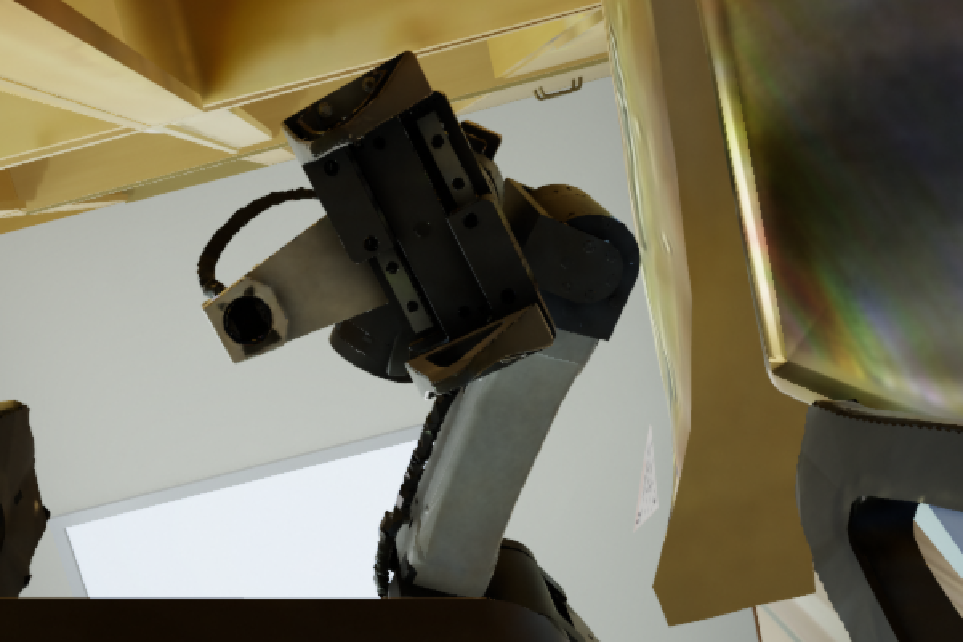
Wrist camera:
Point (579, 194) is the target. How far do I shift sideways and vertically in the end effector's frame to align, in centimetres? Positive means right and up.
[+11.8, -5.9]
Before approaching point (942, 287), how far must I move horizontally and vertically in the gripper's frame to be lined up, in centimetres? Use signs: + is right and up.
[+18.0, -3.9]
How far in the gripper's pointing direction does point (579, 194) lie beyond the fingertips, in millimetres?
413
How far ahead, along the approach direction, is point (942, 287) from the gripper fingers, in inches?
7.3
